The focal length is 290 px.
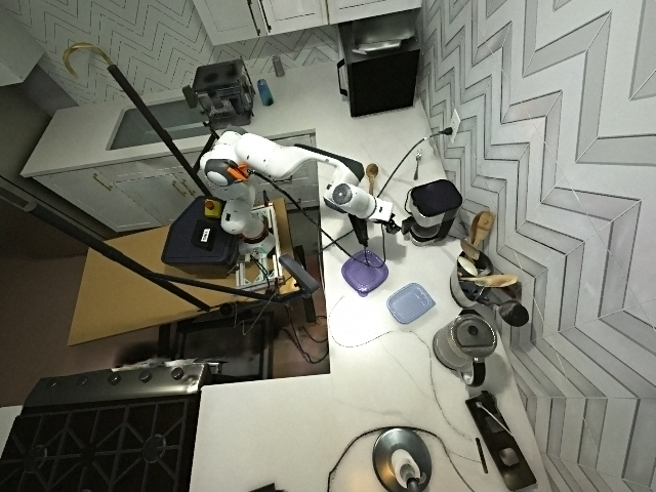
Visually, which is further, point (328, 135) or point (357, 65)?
point (328, 135)

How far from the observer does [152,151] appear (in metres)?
1.810

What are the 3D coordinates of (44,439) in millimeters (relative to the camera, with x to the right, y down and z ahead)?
(-1085, 740, 1103)

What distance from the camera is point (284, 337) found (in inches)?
81.57

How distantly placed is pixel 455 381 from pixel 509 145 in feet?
2.608

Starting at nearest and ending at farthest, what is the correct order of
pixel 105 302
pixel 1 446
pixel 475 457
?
pixel 475 457, pixel 1 446, pixel 105 302

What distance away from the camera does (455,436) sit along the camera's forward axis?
939 mm

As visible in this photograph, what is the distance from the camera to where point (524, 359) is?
0.915 metres

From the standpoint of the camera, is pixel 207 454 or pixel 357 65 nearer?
pixel 207 454

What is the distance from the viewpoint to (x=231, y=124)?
177.8 cm

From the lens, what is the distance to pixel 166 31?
1.776 m

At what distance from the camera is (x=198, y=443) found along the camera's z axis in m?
1.030

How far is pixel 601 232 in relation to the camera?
57.3 cm

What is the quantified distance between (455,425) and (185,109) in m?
2.493

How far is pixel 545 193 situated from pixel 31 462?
1913 millimetres

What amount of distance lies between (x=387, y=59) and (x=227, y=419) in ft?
5.614

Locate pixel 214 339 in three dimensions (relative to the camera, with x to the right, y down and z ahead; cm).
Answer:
(-83.7, 69.3, 213.0)
